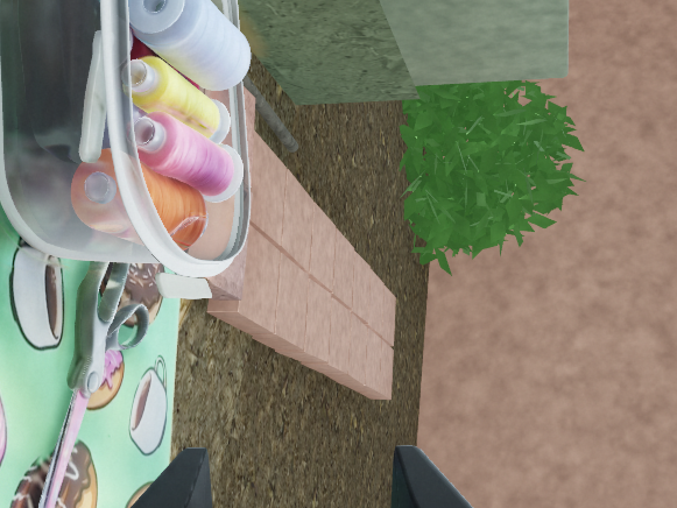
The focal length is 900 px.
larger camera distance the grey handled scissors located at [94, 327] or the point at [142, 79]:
The grey handled scissors located at [94, 327]
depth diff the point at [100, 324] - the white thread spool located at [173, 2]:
0.06 metres
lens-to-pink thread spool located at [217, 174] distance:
0.35 metres
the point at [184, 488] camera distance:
0.10 metres
